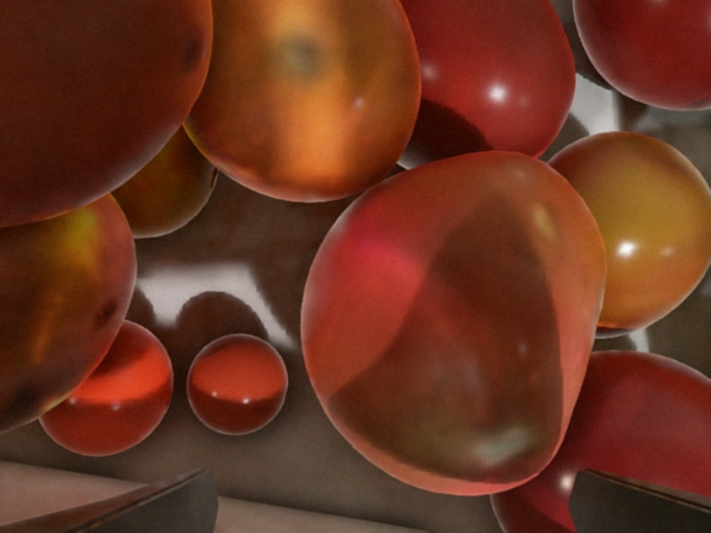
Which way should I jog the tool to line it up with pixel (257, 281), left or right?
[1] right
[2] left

2

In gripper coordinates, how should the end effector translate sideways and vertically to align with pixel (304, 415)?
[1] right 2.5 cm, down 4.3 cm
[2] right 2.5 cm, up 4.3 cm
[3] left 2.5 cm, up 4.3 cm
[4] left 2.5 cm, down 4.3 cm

4

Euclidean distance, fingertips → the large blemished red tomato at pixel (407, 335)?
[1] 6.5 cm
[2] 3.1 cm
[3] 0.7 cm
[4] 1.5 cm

2

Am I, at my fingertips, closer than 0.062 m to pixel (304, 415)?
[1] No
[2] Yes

1

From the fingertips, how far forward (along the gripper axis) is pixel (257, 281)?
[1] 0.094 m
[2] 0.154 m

1

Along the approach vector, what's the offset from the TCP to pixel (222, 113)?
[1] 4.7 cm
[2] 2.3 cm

1

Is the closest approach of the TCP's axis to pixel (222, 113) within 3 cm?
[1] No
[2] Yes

1

